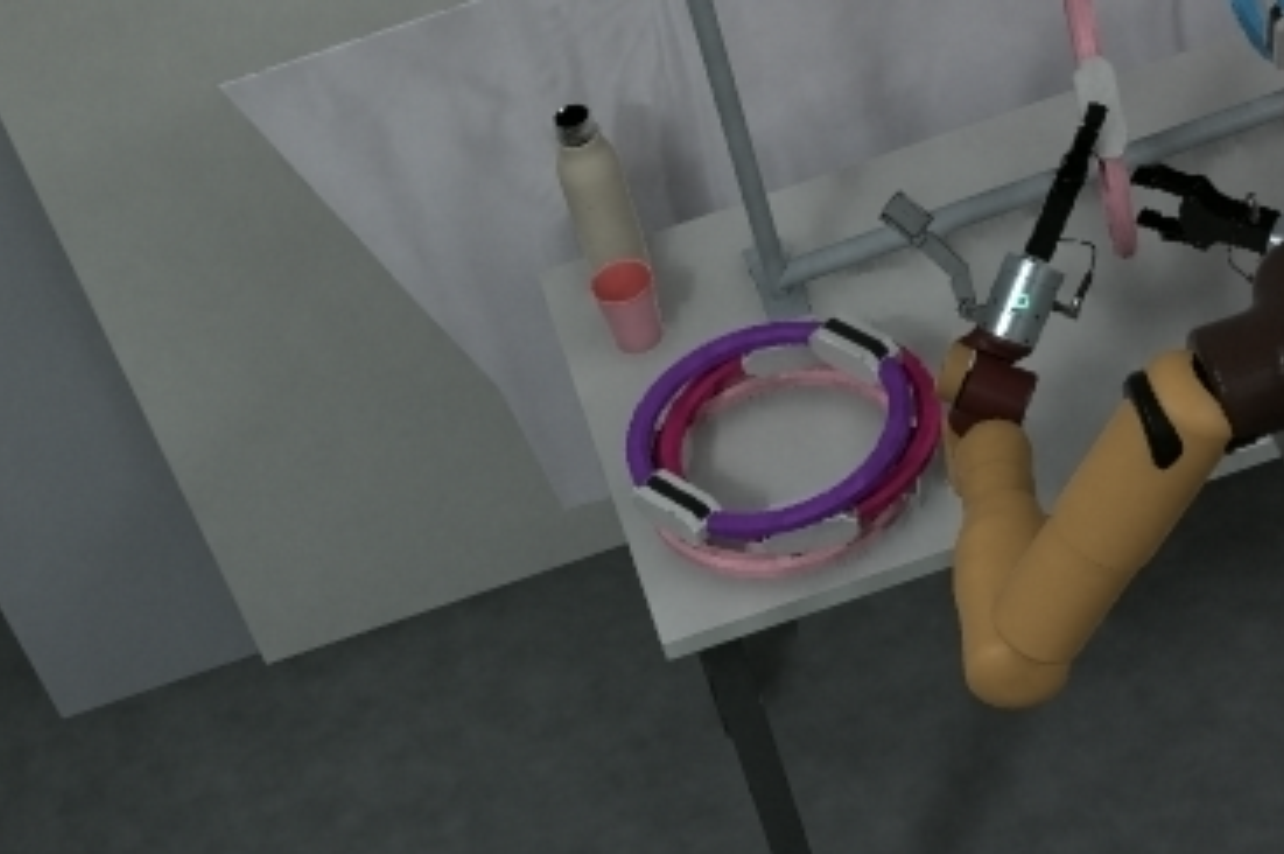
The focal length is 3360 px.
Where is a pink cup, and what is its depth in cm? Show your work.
Position in the image: (638, 327)
Endpoints: (618, 263), (636, 353)
Size in the image = √((636 − 618)² + (353 − 263)²) = 92 px
Real size ≈ 9.5 cm
Depth = focal length × real size ÷ size in the image = 3360 × 9.5 ÷ 92 = 347.0 cm
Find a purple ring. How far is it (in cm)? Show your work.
Position in the image: (701, 516)
Endpoints: (626, 453), (912, 405)
Size in the image = √((912 − 626)² + (453 − 405)²) = 290 px
Real size ≈ 27.9 cm
Depth = focal length × real size ÷ size in the image = 3360 × 27.9 ÷ 290 = 323.3 cm
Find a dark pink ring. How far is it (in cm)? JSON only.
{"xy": [918, 376], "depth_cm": 325.7}
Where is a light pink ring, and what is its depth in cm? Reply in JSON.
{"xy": [1089, 57], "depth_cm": 301.3}
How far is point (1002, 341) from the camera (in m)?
3.044
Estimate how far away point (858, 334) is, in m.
3.262
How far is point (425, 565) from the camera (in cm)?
426.3
